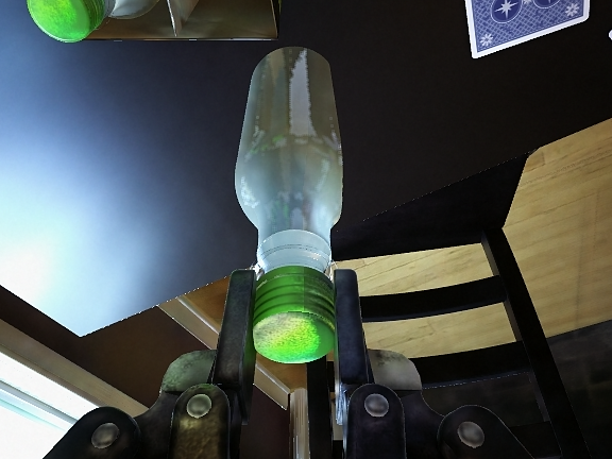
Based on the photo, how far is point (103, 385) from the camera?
1261 millimetres

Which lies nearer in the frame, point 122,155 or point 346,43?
point 346,43

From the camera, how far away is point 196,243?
0.500 metres

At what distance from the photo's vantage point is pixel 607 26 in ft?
1.149

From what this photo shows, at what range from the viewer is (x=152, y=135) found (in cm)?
41.0

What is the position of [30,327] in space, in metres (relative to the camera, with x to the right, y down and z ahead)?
(-0.701, 0.250, 1.143)

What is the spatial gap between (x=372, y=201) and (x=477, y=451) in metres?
0.385

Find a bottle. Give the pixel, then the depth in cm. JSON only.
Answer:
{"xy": [294, 193], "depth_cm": 15.6}

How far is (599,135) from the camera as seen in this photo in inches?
49.24

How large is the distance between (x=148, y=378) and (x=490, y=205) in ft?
3.800

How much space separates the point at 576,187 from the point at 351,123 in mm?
1252

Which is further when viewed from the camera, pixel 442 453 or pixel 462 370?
pixel 462 370

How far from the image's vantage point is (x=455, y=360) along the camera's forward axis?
2.492 ft

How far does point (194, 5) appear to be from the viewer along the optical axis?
0.944 ft

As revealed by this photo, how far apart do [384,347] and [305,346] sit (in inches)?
75.21

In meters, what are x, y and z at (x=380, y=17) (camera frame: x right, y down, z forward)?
(0.058, -0.164, 0.345)

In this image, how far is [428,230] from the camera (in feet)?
2.897

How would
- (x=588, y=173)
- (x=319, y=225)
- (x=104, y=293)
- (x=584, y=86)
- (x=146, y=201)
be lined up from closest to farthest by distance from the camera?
(x=319, y=225) → (x=584, y=86) → (x=146, y=201) → (x=104, y=293) → (x=588, y=173)
